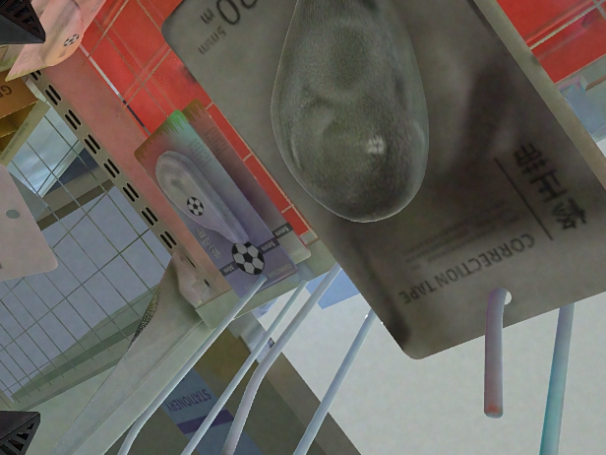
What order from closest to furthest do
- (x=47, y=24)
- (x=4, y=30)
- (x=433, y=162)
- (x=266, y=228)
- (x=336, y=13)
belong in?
(x=4, y=30), (x=336, y=13), (x=433, y=162), (x=266, y=228), (x=47, y=24)

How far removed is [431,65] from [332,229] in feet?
0.233

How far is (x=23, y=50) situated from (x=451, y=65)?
47.1cm

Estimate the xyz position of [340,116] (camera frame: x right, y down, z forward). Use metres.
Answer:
(0.012, -0.035, 0.185)

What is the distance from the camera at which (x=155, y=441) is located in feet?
3.077

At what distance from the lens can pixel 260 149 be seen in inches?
8.56

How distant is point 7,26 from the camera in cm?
14.6

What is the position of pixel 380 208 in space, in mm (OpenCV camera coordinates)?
(26, -6, 196)

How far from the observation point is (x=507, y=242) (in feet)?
0.636

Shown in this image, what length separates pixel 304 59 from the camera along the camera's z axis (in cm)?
18.1

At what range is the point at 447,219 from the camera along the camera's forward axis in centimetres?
20.0

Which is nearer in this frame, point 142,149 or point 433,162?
point 433,162

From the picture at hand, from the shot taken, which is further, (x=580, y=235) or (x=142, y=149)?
(x=142, y=149)

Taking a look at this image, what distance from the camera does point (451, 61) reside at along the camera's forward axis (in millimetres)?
177

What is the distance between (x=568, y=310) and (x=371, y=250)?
0.081m

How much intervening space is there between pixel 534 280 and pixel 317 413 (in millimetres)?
146

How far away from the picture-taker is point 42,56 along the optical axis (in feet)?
1.791
